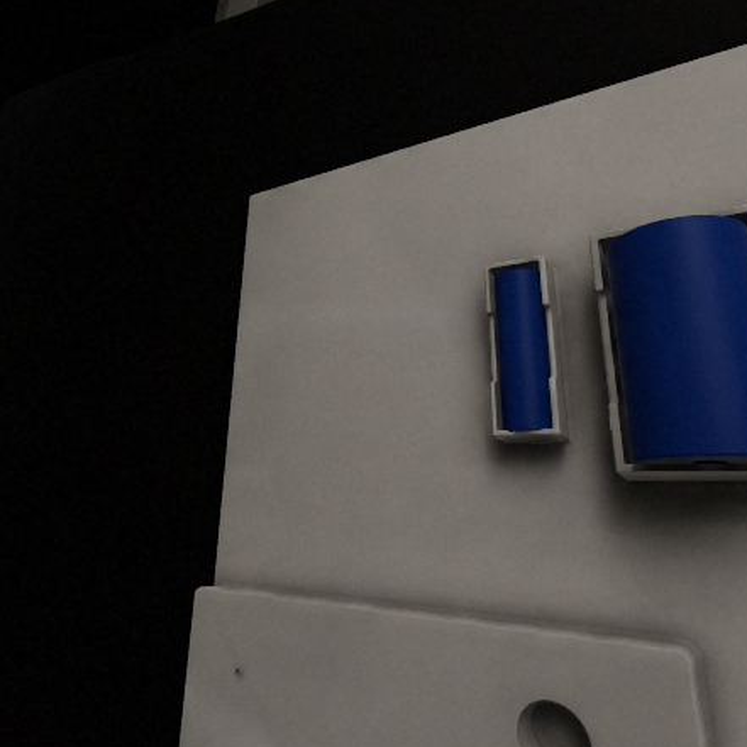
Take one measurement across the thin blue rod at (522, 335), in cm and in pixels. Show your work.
Real size ≈ 4.9 cm
Edge pixels: (518, 269), (528, 431)
Apparent size = √((528 − 518)² + (431 − 269)²) = 162 px
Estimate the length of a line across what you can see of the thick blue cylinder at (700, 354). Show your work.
Real size ≈ 5.9 cm
Edge pixels: (684, 217), (714, 463)
Apparent size = √((714 − 684)² + (463 − 217)²) = 248 px
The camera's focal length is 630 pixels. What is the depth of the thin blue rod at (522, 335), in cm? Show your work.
Depth = focal length × real size ÷ apparent size = 630 × 4.9 ÷ 162 = 19.1 cm
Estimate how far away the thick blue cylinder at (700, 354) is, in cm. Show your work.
Depth = focal length × real size ÷ apparent size = 630 × 5.9 ÷ 248 = 15.0 cm
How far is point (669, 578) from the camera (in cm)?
15.9
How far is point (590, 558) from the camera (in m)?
0.17
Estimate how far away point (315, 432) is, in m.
0.23
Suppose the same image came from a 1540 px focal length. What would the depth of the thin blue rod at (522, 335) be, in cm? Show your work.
Depth = focal length × real size ÷ apparent size = 1540 × 4.9 ÷ 162 = 46.6 cm
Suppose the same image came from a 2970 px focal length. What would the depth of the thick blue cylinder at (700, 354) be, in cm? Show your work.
Depth = focal length × real size ÷ apparent size = 2970 × 5.9 ÷ 248 = 70.7 cm
